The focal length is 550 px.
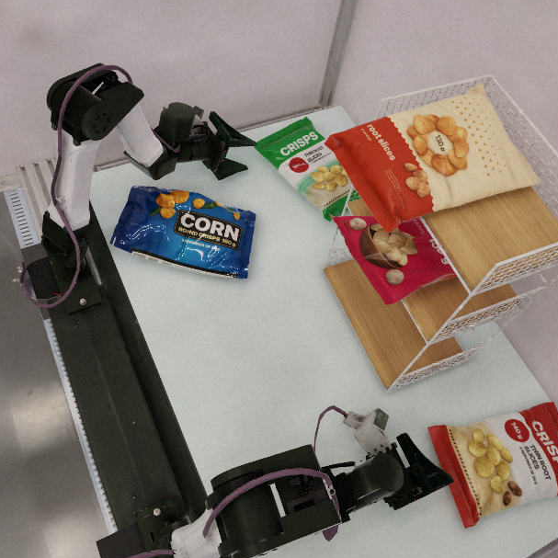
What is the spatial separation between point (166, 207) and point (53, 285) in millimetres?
281

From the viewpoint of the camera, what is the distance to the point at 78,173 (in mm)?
941

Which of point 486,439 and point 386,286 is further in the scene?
point 486,439

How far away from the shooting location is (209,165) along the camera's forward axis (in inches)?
48.79

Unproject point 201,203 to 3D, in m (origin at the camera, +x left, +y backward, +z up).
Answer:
(0.165, -1.163, 0.161)

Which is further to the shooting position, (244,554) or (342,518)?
(342,518)

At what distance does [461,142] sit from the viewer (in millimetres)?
778

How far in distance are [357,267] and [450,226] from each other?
0.440m

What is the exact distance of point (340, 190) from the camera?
127.2cm

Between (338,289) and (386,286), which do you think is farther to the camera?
(338,289)

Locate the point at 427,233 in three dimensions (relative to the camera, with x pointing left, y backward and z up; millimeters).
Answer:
(-245, -903, 75)

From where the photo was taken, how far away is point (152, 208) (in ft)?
3.740

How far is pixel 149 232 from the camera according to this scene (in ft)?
3.692

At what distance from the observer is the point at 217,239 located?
3.781ft

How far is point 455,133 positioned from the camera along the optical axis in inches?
30.70

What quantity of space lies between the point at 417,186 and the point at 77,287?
0.715 m

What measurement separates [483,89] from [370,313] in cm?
49.6
